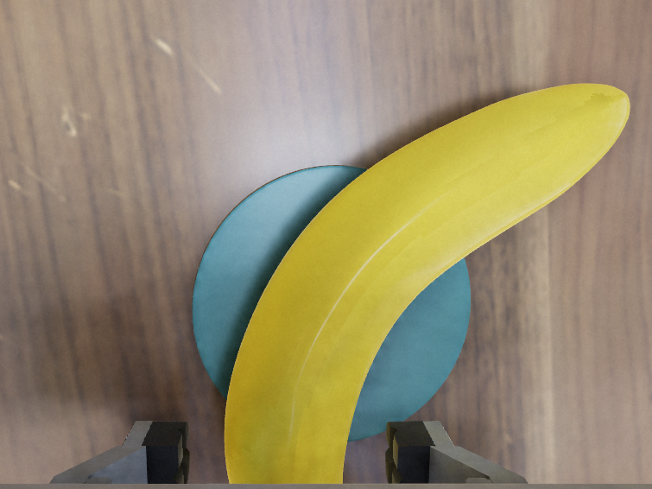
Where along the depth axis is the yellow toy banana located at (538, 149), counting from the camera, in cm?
15.4 centimetres
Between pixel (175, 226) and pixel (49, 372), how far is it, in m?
0.058 metres
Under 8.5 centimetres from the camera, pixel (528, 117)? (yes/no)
no
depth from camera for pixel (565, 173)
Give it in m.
0.160 metres
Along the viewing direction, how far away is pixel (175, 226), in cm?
17.8 centimetres
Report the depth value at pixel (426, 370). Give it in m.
0.196 metres
